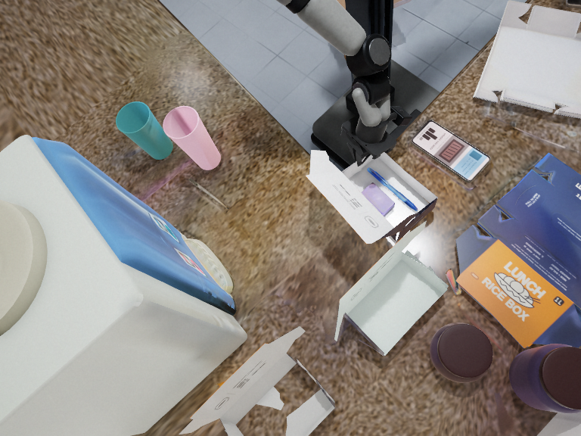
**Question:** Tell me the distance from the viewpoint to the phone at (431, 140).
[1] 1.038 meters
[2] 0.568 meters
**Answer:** 1

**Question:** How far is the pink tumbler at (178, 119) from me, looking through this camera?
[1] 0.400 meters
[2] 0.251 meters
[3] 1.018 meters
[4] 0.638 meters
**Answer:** 3

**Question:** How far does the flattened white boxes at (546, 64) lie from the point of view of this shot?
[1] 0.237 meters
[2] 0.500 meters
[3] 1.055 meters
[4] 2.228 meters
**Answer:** 3

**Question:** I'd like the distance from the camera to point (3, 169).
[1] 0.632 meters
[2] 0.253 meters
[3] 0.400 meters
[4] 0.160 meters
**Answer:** 1

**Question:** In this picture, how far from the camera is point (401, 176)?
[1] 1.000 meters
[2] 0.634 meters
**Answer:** 1

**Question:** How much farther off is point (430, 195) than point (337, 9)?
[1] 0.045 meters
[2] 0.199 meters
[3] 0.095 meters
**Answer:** 2

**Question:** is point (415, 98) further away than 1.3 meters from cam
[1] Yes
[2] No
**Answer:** 1

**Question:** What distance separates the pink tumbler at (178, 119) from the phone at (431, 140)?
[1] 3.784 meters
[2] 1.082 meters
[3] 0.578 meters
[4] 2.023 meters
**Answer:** 3

